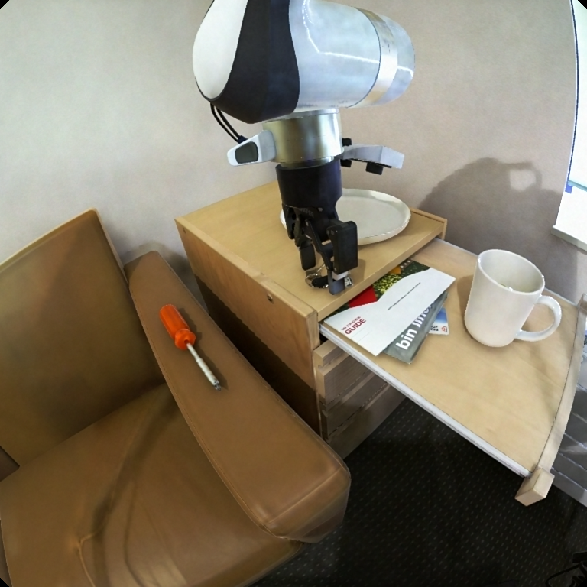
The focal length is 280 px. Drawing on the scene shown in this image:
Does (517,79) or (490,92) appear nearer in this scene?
(517,79)

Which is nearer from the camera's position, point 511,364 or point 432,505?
point 511,364

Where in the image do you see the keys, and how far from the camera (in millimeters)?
(323, 280), 387 millimeters

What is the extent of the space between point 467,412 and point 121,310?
0.646m

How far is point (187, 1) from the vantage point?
19.80 inches

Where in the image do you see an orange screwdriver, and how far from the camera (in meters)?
(171, 319), 0.380 meters

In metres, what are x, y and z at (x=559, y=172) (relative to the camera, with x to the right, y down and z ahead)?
(0.503, -0.230, 0.327)

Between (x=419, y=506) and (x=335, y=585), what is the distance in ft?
1.172

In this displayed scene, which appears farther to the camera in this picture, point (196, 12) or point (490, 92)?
point (196, 12)

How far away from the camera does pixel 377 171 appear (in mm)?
301

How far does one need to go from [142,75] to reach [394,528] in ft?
5.092

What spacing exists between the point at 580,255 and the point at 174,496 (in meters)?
0.916

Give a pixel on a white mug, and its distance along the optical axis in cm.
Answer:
[504, 316], 25.6 cm

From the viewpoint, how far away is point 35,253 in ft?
1.382

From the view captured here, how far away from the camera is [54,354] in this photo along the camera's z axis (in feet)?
1.507

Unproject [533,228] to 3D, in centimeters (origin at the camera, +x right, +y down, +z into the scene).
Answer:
(50.1, -13.7, 42.8)

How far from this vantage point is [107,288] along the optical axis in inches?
20.52

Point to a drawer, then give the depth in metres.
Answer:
(345, 399), 0.506 metres

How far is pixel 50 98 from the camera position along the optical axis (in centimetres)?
43.3

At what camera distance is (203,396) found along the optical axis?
306mm

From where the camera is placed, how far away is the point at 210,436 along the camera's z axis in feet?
0.864
